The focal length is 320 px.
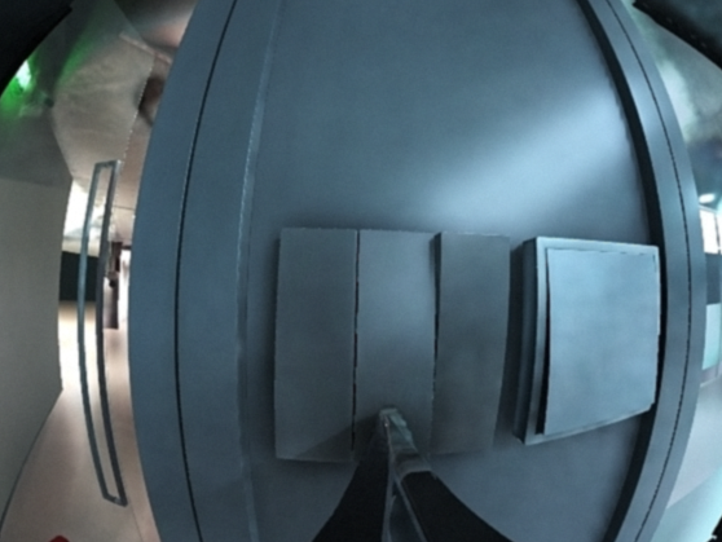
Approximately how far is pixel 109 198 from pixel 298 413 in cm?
134.4

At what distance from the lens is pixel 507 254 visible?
4.39 inches

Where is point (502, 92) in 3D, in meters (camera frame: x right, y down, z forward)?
(0.070, -0.087, 0.131)

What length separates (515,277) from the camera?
0.408ft

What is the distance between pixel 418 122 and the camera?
12.8 centimetres

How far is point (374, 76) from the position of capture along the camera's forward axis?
0.13m

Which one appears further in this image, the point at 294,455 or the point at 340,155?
the point at 340,155

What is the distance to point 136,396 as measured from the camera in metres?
0.11

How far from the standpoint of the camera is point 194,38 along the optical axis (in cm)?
11.9

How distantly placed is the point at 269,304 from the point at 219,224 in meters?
0.04

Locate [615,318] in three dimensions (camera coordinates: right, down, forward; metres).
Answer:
(0.112, 0.022, 0.111)

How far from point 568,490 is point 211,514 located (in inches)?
6.83

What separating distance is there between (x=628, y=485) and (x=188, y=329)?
0.813 ft

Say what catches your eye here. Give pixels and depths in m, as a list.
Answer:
- wide rocker [613,307]: 0.112 m

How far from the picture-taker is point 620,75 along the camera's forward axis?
13.1 cm

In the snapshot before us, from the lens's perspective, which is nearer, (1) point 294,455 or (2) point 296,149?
(1) point 294,455

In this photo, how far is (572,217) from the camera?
0.420 ft
